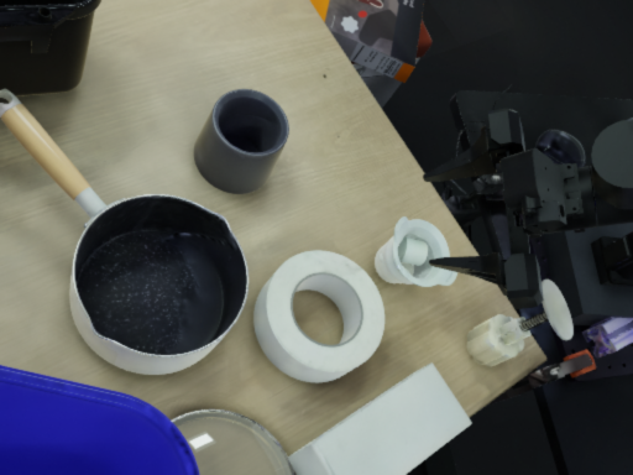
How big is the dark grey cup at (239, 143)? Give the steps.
Actual span ≈ 11.9 cm
Opposite edges: (217, 189), (265, 94)
Span in the image = √((265 - 217)² + (189 - 94)²) = 106 px
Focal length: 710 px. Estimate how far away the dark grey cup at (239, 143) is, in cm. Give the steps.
Distance = focal length × actual span / span in the image = 710 × 11.9 / 106 = 79.7 cm
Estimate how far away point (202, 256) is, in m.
0.768
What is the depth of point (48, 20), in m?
0.632
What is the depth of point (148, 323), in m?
0.718
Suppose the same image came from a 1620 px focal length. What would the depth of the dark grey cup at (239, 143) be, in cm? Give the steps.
Distance = focal length × actual span / span in the image = 1620 × 11.9 / 106 = 181.9 cm
